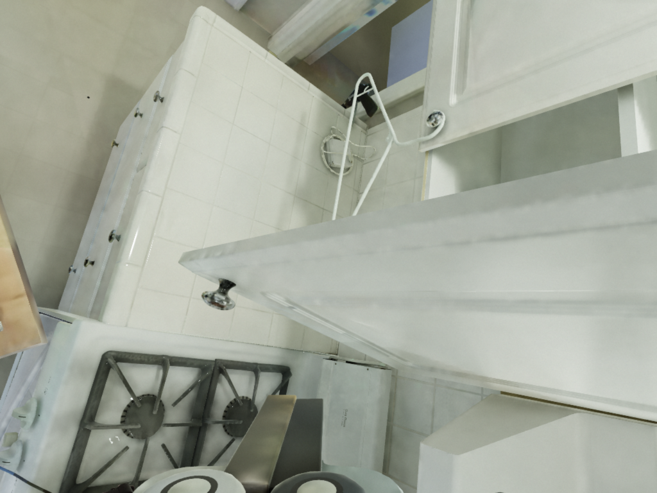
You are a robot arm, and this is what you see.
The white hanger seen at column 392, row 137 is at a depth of 694 mm.
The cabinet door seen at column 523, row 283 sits 160 mm from the camera.
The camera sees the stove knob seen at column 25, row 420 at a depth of 640 mm.
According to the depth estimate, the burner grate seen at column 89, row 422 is 661 mm from the camera.
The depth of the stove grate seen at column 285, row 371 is 970 mm.
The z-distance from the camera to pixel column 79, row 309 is 962 mm.
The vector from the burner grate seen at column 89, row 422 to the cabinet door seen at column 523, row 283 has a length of 784 mm.
